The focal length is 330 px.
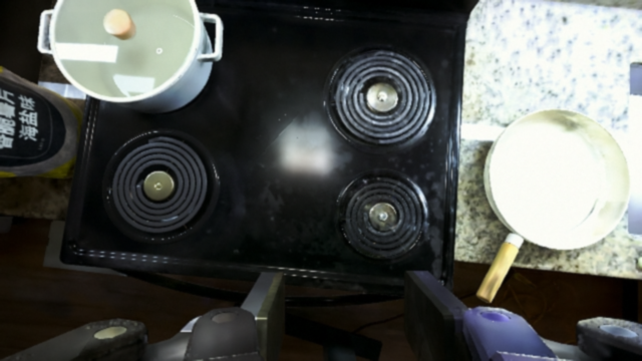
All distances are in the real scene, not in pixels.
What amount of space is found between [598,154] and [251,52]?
0.771m

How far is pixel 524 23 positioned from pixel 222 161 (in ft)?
2.427

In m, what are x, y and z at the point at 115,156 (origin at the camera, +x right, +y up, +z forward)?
(-0.405, 0.046, 0.645)

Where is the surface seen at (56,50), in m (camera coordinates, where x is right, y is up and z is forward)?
(-0.438, 0.215, 0.541)

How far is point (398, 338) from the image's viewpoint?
1488 mm

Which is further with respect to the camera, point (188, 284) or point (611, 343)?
point (188, 284)

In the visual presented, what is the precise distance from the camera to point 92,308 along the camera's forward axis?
1494 mm

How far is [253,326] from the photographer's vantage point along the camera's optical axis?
0.061 m

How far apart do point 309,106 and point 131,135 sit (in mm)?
360

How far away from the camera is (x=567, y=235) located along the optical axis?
69.1 cm

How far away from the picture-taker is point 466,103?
0.727 meters

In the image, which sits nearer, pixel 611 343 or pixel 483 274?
pixel 611 343

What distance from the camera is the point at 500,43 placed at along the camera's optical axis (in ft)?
2.429

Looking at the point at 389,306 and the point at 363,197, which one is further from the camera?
the point at 389,306

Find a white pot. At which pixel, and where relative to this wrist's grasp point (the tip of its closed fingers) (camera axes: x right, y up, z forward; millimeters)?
[184,93], offset (-256, 198, 482)

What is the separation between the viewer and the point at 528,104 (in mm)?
727

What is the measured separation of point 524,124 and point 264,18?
60.1 cm

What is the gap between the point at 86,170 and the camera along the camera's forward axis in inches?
25.39

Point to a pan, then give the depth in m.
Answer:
[571, 177], 0.707 m
